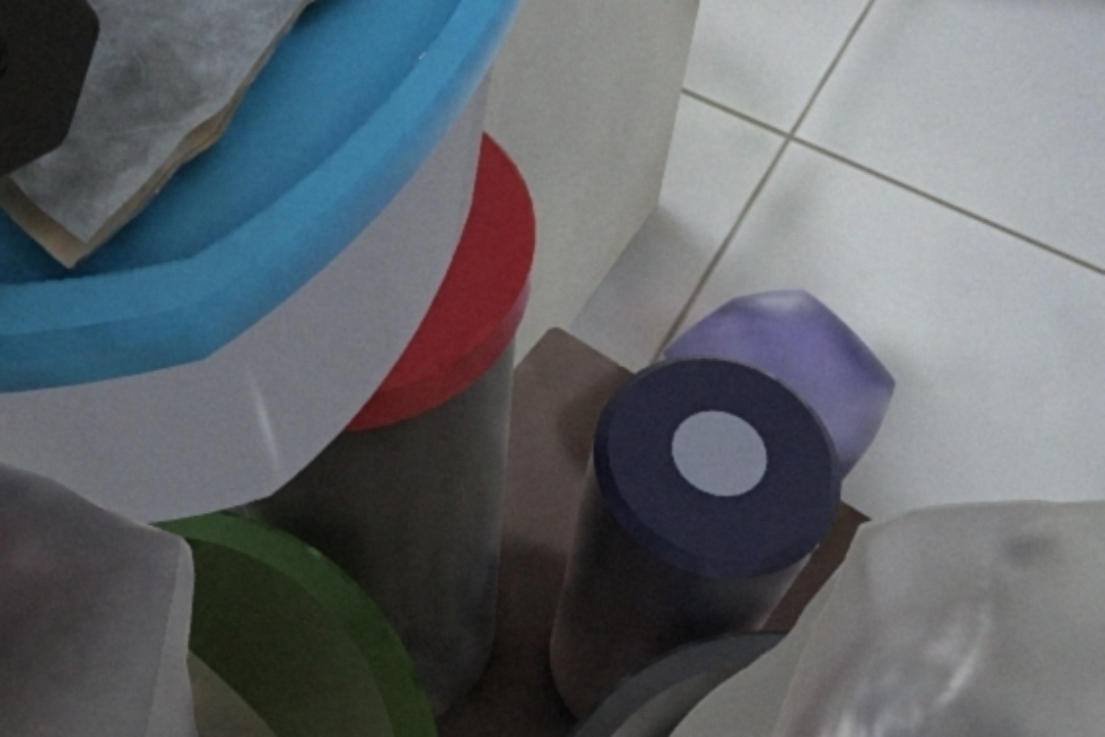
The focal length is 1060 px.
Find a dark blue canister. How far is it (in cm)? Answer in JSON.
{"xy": [653, 528], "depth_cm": 30.1}
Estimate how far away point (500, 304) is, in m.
0.24
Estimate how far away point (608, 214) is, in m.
0.76
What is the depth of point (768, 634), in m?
0.33
